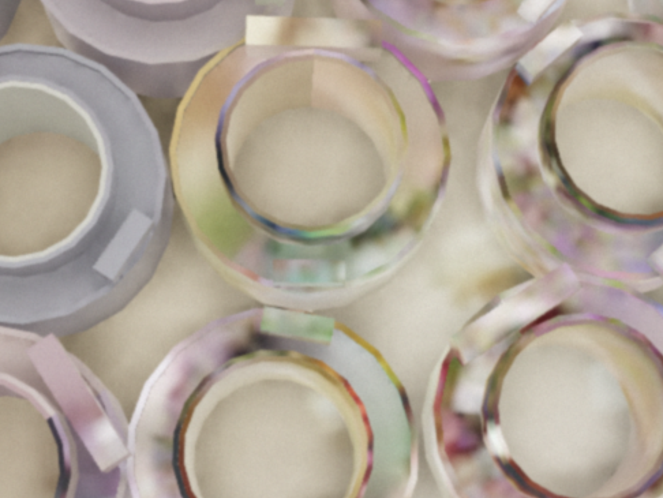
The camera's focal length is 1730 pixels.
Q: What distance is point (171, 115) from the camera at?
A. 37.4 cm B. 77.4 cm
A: A
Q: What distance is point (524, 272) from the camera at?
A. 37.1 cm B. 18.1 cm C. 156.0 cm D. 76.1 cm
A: A
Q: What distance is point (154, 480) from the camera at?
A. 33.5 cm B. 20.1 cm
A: A
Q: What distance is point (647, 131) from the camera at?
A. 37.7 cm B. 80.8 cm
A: A
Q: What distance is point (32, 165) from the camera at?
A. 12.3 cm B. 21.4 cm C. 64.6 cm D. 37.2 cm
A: D
